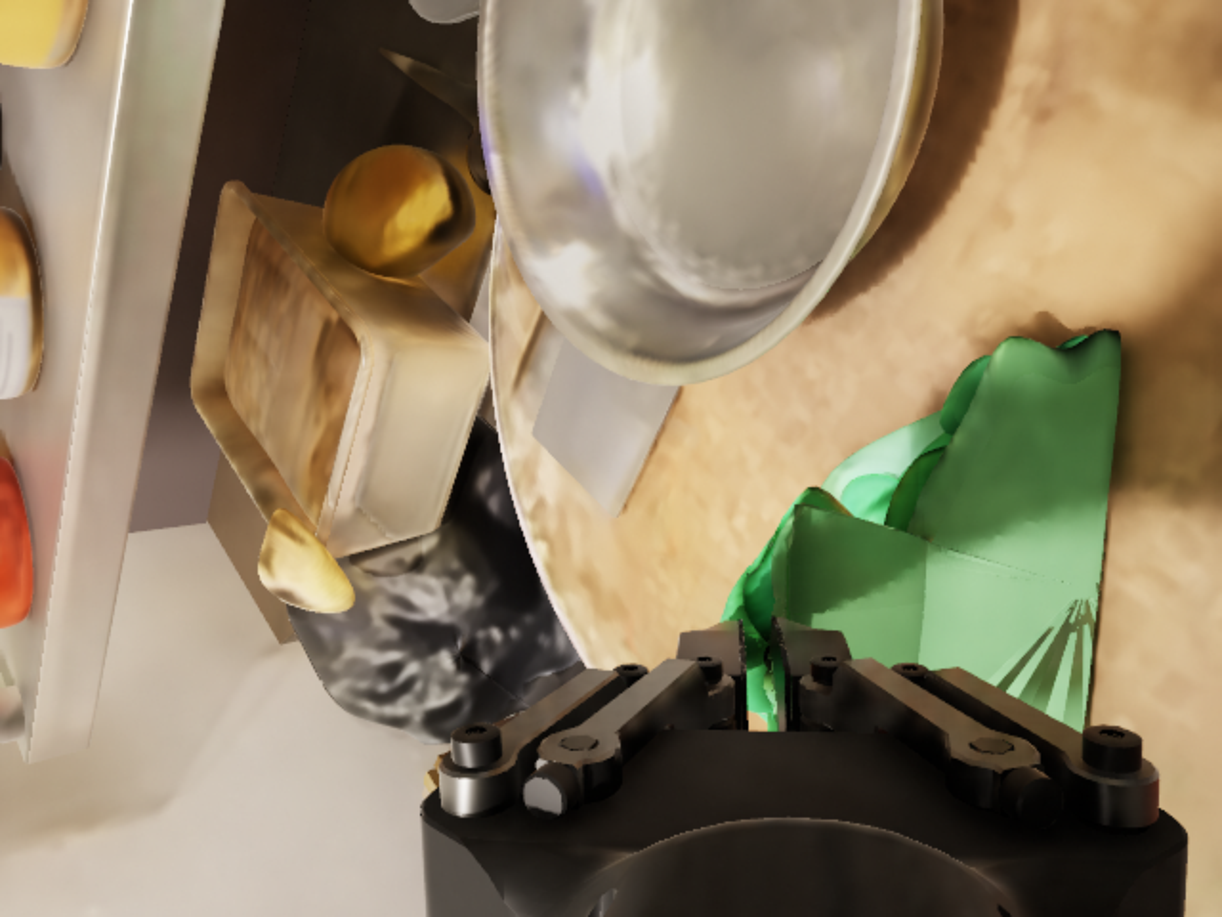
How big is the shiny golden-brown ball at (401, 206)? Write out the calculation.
Physical size ~ 8.9 cm
Endpoints: (338, 254), (454, 167)
Apparent size = sqrt((454 - 338)**2 + (254 - 167)**2) = 145 px
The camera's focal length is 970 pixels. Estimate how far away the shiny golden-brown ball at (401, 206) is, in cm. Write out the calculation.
Distance = focal length * physical size / apparent size = 970 * 8.9 / 145 = 59.5 cm
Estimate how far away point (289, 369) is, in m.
0.593
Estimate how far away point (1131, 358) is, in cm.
27.8
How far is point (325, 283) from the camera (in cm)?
53.6
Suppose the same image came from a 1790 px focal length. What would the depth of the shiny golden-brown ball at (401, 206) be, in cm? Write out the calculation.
Distance = focal length * physical size / apparent size = 1790 * 8.9 / 145 = 109.9 cm
